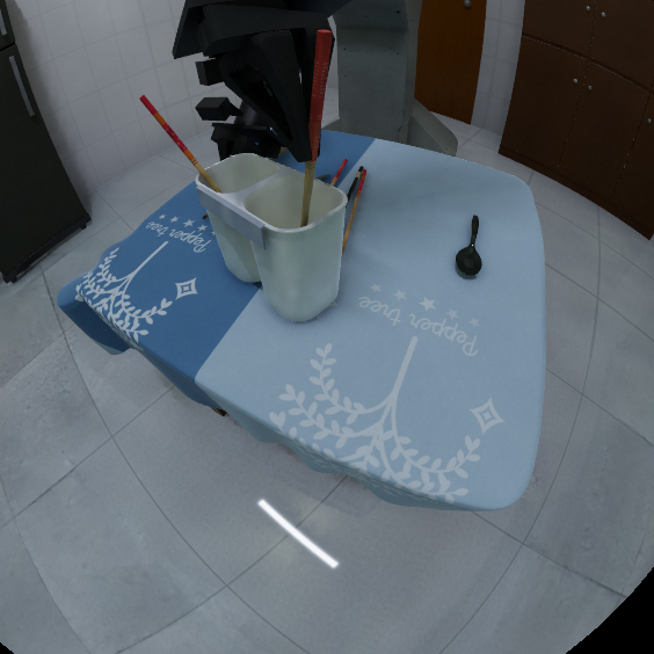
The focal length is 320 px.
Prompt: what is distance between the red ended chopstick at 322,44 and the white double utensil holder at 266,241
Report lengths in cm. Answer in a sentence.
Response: The estimated distance from the white double utensil holder at 266,241 to the red ended chopstick at 322,44 is 15.2 cm.

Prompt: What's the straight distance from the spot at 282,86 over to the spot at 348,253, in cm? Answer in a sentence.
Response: The distance separating the spot at 282,86 and the spot at 348,253 is roughly 25.3 cm.

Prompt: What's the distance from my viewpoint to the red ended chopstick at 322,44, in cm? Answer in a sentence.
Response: The red ended chopstick at 322,44 lies at roughly 10.3 cm from the camera.

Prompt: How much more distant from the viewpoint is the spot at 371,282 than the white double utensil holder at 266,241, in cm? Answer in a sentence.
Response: How much farther the spot at 371,282 is than the white double utensil holder at 266,241 from the camera: 11.2 cm.

